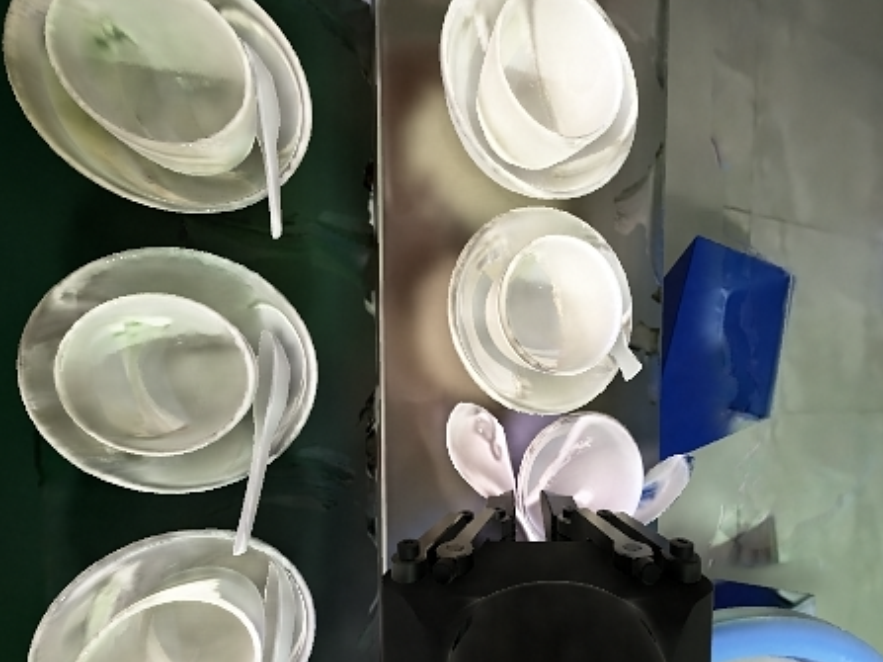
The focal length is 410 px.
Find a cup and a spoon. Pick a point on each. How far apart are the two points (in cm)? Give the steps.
Cup: at (546, 60), depth ~ 23.0 cm
Spoon: at (273, 410), depth ~ 20.8 cm
Gap in the image plane ~ 24.0 cm
Depth gap = 23.0 - 20.8 = 2.2 cm
Distance = sqrt(gap in the image plane**2 + depth gap**2) = sqrt(24.0**2 + 2.2**2) = 24.1 cm
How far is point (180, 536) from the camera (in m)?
0.196
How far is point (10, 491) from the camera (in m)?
0.210
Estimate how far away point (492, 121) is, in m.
0.210
